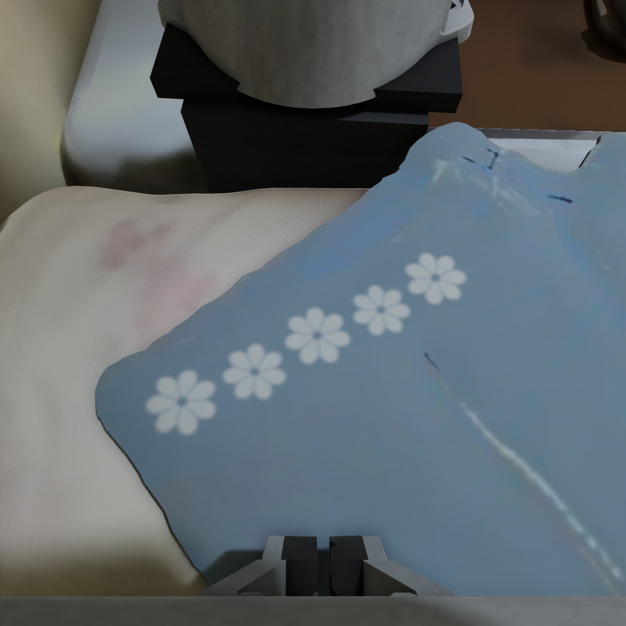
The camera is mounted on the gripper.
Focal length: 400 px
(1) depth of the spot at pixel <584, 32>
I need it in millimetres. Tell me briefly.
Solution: Roughly 598 mm.
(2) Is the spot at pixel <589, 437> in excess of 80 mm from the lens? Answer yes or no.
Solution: yes
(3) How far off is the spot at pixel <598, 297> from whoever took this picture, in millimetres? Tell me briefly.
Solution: I'd estimate 172 mm.
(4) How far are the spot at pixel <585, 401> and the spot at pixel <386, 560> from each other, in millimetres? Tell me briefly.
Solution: Somewhere around 104 mm.
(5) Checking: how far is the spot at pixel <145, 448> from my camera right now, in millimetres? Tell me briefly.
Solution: Approximately 154 mm.
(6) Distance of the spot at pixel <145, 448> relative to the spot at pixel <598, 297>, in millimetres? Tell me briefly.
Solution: It's about 195 mm.
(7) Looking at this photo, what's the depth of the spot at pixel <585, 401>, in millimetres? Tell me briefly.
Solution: Depth: 155 mm.
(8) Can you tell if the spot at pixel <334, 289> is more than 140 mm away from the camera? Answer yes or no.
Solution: yes
